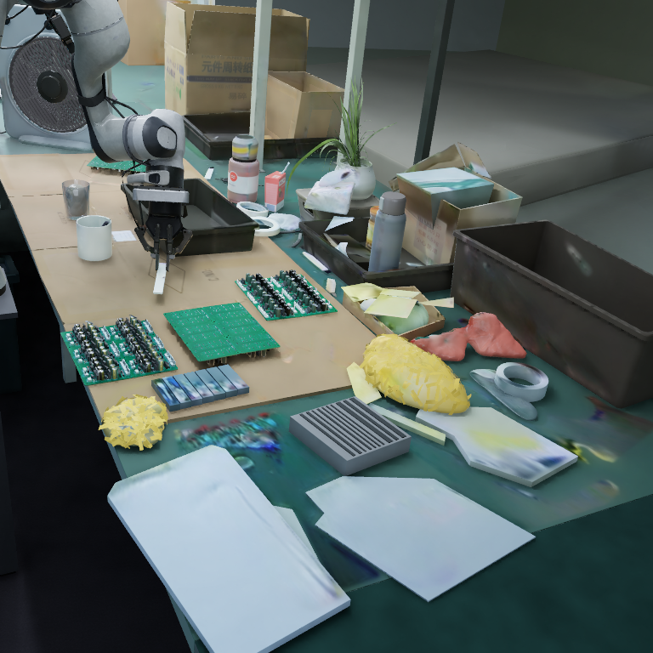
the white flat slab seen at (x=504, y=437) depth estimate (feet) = 5
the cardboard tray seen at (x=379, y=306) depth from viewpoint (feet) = 6
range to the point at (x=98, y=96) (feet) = 6
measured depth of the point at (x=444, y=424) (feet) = 5
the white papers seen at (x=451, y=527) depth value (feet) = 4
